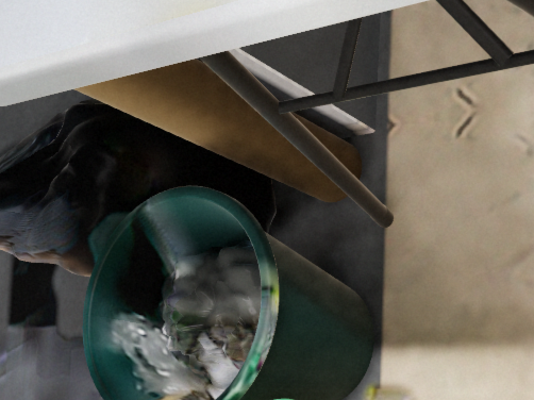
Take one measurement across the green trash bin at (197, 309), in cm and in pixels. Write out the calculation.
Real span ≈ 34.6 cm
Edges: (83, 324), (340, 281)
Span in pixels = √((340 - 83)² + (324 - 281)²) = 261 px
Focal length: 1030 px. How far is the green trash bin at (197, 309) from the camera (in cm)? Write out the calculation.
Distance = focal length · real span / span in pixels = 1030 · 34.6 / 261 = 136.5 cm
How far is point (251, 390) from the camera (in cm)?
124.6
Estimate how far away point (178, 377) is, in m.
1.42
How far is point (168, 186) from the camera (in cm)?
135.7
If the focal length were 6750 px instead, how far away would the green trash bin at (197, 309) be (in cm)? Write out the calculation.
Distance = focal length · real span / span in pixels = 6750 · 34.6 / 261 = 894.8 cm
